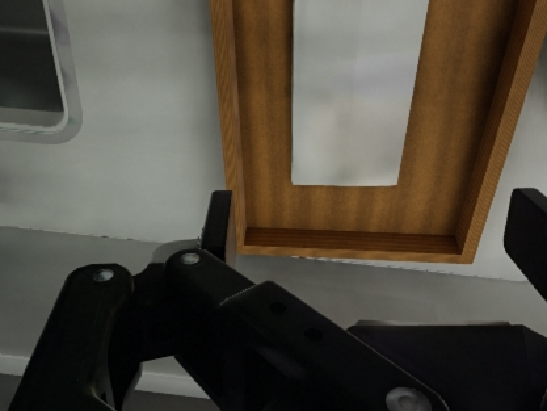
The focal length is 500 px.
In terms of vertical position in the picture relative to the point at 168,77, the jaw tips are further down.
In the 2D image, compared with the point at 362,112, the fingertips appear lower.
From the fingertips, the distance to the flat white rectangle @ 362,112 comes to 10.9 cm.
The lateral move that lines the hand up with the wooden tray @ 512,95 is 8.5 cm right.
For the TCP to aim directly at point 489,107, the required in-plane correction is 8.5 cm right and 0.6 cm up.
